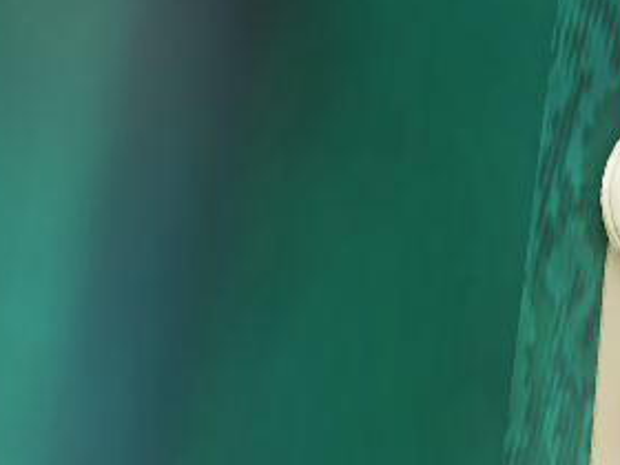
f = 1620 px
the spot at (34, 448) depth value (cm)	83.9
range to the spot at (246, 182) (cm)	86.6
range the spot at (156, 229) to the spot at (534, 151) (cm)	20.4
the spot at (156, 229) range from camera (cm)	86.7
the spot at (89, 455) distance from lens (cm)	83.2
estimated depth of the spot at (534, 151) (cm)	83.8
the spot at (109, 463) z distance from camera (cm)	82.8
